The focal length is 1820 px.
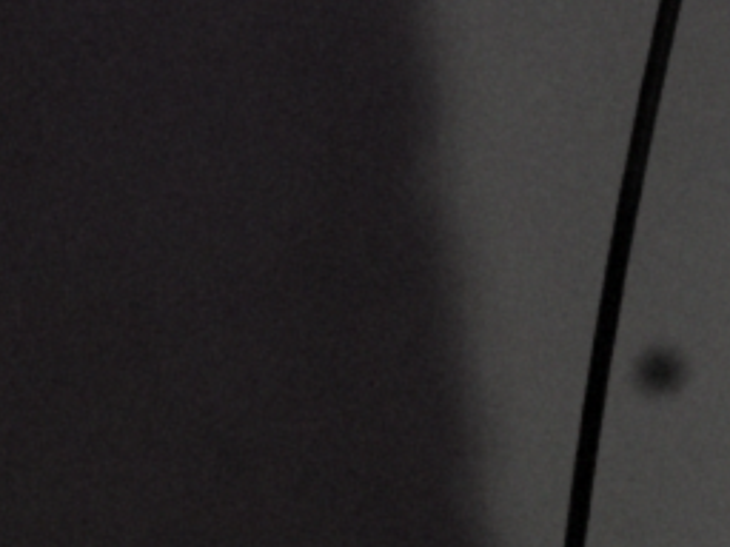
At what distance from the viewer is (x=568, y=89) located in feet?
0.534

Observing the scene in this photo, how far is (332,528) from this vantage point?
6.60 inches

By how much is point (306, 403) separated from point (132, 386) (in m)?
0.016

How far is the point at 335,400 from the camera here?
0.547 feet

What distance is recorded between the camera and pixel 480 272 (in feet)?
0.540

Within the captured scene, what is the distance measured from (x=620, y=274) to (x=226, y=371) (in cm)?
7.4

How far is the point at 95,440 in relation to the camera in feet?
0.553

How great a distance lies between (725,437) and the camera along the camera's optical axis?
0.539ft

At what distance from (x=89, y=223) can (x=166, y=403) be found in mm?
17

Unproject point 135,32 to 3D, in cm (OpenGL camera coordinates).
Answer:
(-2.0, 2.1, -16.5)

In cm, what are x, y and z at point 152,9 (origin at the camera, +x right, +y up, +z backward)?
(-1.9, 2.3, -16.5)

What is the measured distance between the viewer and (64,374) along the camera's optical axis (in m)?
0.168

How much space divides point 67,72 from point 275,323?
0.029 metres

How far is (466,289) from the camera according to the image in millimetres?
165
